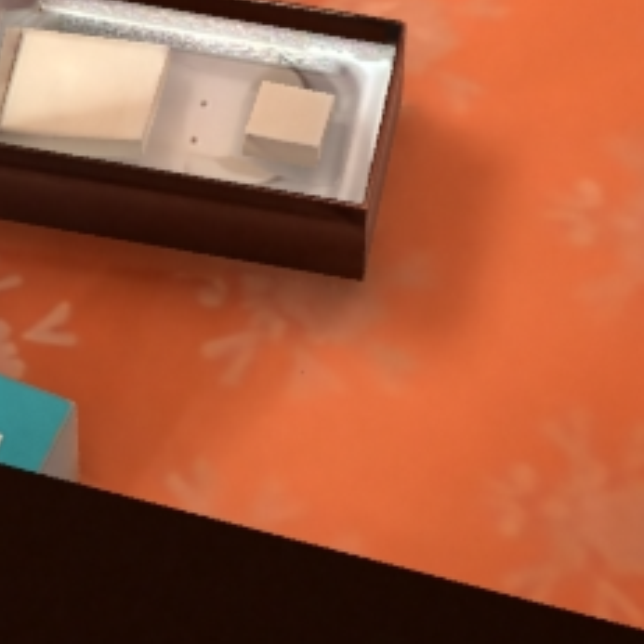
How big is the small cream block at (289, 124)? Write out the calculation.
Real size ≈ 3.3 cm
Endpoints: (251, 117), (326, 132)
Size in the image = sqrt((326 - 251)^2 + (132 - 117)^2) = 76 px
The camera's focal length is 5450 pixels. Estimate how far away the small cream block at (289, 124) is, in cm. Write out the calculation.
Distance = focal length * real size / size in the image = 5450 * 3.3 / 76 = 236.6 cm
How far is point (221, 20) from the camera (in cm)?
235.6
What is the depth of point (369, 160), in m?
2.32
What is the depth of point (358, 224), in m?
2.29
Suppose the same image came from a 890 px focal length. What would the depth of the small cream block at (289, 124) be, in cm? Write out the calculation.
Distance = focal length * real size / size in the image = 890 * 3.3 / 76 = 38.6 cm
